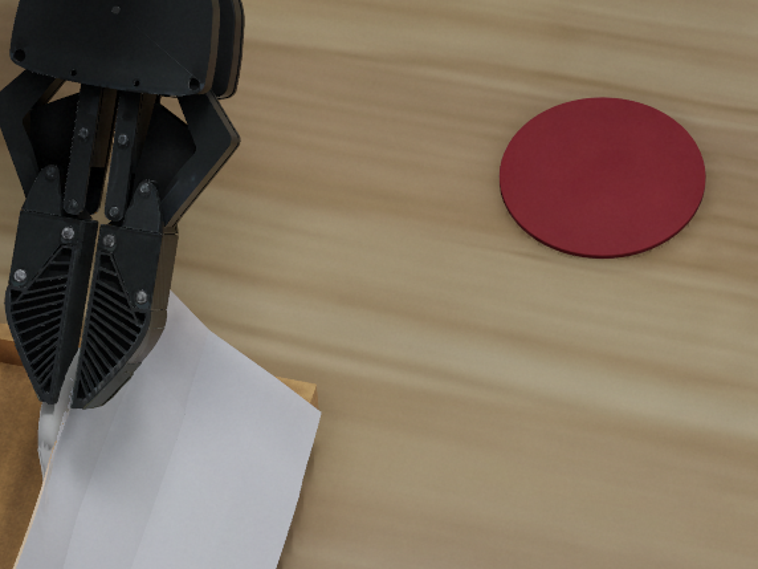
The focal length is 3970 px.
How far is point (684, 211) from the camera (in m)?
1.721
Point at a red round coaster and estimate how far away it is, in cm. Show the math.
Location: (566, 161)
Edge pixels: (499, 177), (706, 177)
Apparent size = 706 - 499 = 207 px
Real size ≈ 9.0 cm
Distance from the camera = focal length * real size / apparent size = 3970 * 9.0 / 207 = 172.6 cm
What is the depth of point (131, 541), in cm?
154.2
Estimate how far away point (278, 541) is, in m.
1.607
